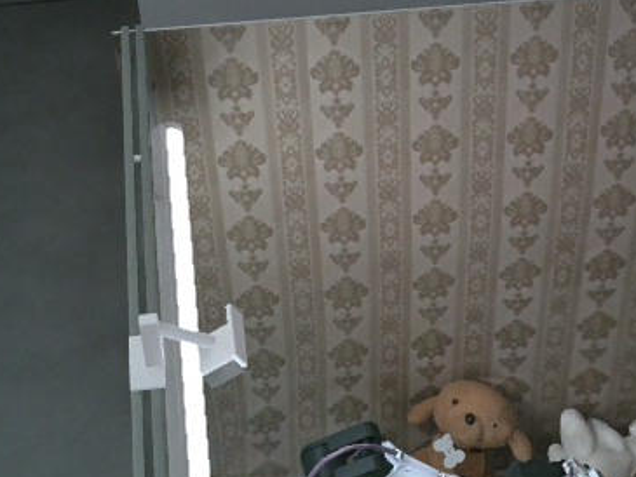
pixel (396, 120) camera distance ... 6.7 ft
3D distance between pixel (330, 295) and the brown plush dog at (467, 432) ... 1.1 ft
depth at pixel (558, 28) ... 6.5 ft
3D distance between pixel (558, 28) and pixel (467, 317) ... 1.8 ft
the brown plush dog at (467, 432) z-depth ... 7.6 ft
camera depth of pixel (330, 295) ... 7.4 ft
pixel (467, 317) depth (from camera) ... 7.6 ft
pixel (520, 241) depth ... 7.3 ft
